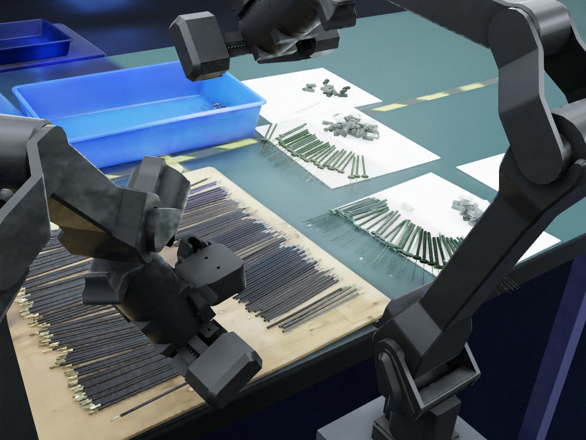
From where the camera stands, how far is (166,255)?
0.985 m

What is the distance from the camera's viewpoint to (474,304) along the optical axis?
2.027 ft

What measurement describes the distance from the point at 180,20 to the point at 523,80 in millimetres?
354

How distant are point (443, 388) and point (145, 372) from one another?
0.322m

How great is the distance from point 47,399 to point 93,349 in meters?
0.082

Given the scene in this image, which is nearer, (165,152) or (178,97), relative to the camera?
(165,152)

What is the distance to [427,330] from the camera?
63.8 cm

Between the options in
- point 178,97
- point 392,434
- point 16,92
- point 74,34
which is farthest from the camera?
point 74,34

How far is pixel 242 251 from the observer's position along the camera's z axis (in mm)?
1000

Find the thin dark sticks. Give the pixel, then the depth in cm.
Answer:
(279, 296), 91.8 cm

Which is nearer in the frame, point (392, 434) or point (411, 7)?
point (411, 7)

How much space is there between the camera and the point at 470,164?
1302 mm

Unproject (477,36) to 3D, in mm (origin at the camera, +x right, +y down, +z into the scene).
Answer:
(131, -130, 516)

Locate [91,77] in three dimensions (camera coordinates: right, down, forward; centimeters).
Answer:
(-38.1, -26.9, 137.7)

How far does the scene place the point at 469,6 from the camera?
1.690 feet

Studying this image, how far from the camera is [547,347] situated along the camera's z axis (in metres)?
1.459

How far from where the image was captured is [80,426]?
28.47 inches

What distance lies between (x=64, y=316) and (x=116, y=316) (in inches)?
2.43
